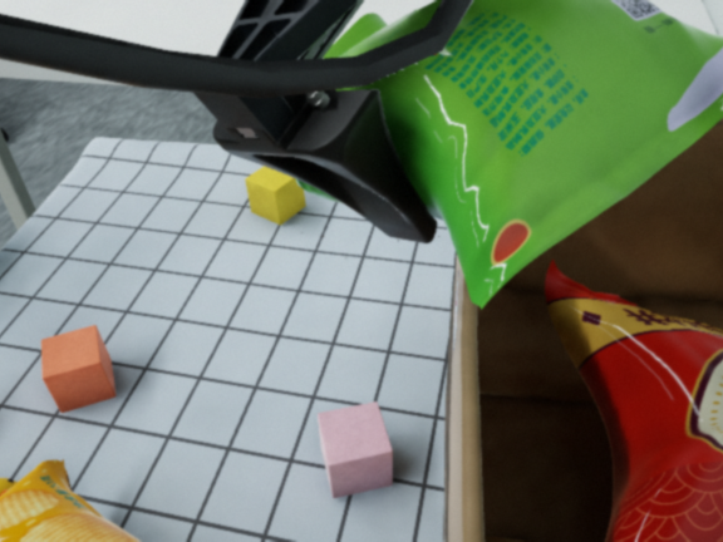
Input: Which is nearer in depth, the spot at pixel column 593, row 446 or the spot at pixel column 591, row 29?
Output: the spot at pixel column 591, row 29
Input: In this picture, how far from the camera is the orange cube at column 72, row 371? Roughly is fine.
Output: 41 centimetres
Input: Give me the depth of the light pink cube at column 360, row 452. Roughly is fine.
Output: 36 centimetres
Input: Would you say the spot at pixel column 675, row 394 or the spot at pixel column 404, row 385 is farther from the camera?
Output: the spot at pixel column 404, row 385
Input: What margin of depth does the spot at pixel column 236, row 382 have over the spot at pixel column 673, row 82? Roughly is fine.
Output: 25 centimetres
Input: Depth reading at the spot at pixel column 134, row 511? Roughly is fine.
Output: 37 centimetres
